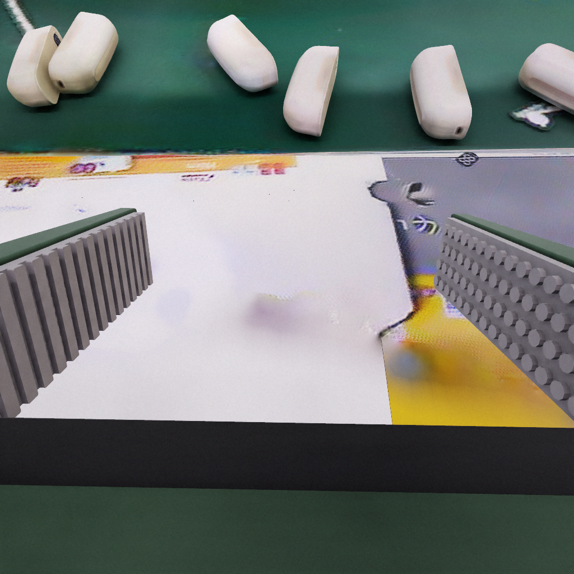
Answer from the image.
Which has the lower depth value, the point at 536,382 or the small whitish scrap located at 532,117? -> Looks like the point at 536,382.
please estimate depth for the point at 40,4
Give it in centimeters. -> Depth: 48.1 centimeters.
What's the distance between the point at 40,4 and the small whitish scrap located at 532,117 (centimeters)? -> Around 61.8 centimeters, point to point.
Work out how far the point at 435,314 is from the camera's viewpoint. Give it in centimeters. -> The point at 435,314 sits about 25.0 centimeters away.
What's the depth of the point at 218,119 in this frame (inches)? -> 14.3 inches, roughly.
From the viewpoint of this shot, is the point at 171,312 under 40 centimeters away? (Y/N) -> Y
